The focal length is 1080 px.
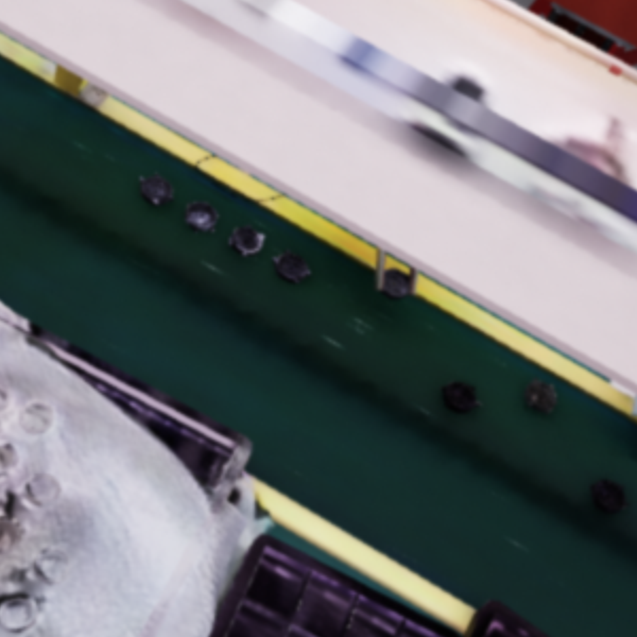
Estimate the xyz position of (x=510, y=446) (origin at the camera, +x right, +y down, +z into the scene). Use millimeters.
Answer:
(273, 182, 1569)

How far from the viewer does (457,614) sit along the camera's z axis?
1.385 m

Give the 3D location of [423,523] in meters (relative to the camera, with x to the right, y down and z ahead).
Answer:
(0.138, 0.269, 1.455)

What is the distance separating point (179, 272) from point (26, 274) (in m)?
0.218

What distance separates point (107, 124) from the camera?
5.543 feet

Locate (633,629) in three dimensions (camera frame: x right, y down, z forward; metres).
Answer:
(0.412, 0.405, 1.461)

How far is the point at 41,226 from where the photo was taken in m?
1.539

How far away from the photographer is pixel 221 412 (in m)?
1.456

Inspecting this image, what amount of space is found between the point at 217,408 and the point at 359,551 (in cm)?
26.3

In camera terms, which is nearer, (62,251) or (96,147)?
(62,251)

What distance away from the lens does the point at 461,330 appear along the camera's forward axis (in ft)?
5.469

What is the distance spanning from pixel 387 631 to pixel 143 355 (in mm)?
478

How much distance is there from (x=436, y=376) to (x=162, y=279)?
1.393 feet

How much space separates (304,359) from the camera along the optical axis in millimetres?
1546

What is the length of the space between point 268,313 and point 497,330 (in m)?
0.364

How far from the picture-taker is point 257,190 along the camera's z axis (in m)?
1.693

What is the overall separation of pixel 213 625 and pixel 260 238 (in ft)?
1.984

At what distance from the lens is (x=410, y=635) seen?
131.2 cm

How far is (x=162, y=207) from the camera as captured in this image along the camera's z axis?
162.7 centimetres
